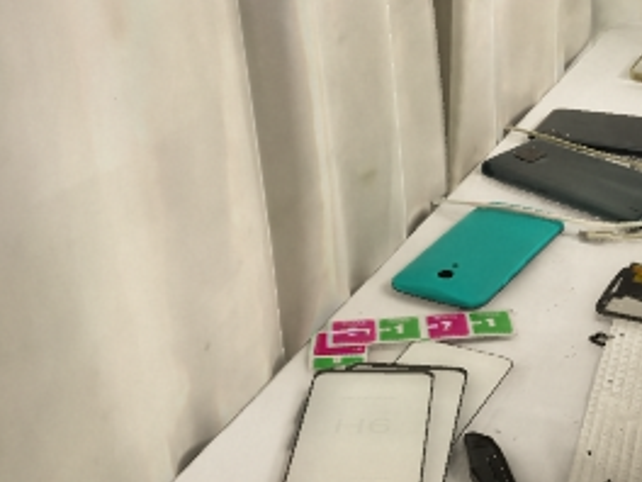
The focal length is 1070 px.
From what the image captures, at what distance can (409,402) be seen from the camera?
23.30 inches

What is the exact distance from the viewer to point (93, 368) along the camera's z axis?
503 mm

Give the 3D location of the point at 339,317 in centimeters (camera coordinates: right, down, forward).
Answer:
(1.2, 5.0, 70.2)

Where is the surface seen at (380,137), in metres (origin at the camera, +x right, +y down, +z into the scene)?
(0.041, -0.072, 0.742)

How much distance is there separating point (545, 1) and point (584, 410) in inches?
21.44

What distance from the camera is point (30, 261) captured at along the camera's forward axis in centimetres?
45.8

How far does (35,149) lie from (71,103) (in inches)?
1.35

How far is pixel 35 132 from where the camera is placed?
0.45 meters

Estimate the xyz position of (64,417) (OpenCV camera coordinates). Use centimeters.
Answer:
(-11.7, 8.0, 49.1)

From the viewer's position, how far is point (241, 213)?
59.4cm

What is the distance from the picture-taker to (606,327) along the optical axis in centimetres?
65.8

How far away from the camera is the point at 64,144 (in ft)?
1.55

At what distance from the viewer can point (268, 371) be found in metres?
0.65

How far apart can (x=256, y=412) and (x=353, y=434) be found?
0.07 meters

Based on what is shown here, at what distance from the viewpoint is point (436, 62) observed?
805mm

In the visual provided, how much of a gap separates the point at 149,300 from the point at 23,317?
10.2cm

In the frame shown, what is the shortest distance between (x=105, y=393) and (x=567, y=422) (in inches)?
9.73

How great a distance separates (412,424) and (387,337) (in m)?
0.10
